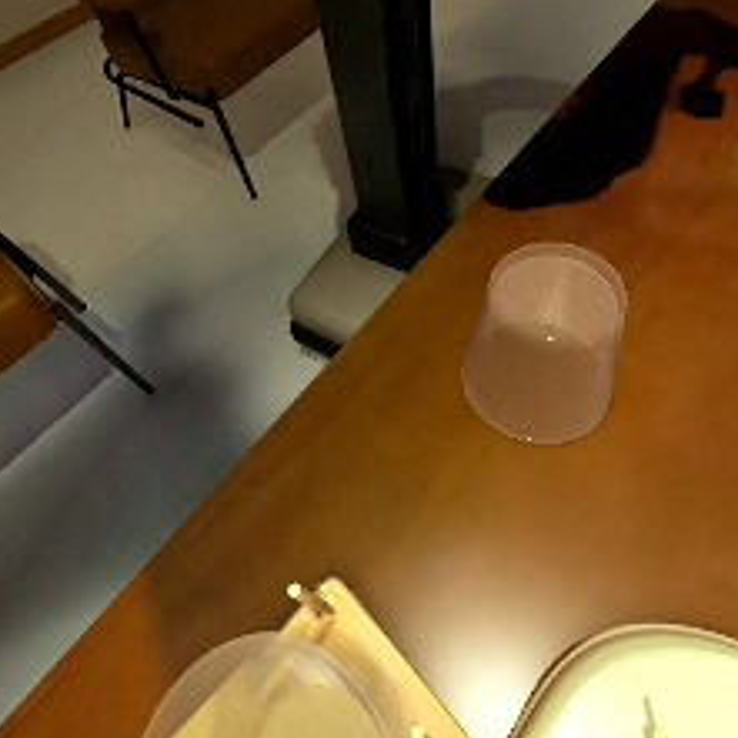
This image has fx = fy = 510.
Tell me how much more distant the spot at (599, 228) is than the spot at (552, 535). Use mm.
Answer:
95 mm
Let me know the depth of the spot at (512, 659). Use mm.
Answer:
306 mm
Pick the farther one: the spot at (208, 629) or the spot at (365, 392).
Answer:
the spot at (365, 392)
